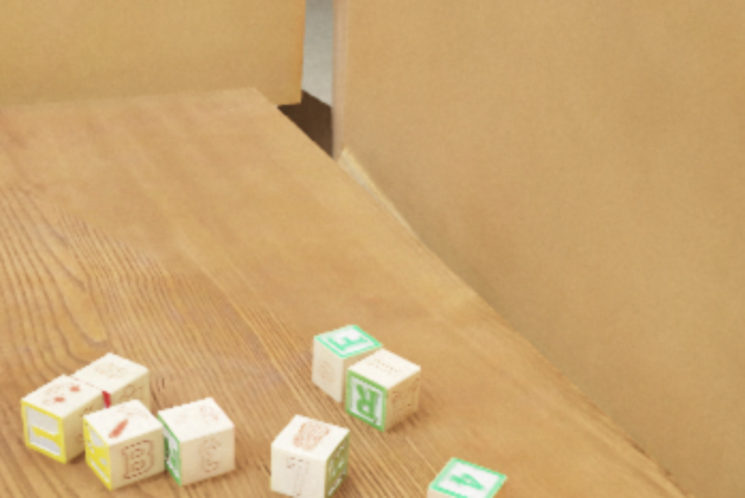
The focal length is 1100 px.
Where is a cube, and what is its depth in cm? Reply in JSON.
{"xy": [383, 379], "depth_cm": 60.2}
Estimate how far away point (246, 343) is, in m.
0.690
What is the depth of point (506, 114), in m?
0.744
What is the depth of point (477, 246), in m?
0.814
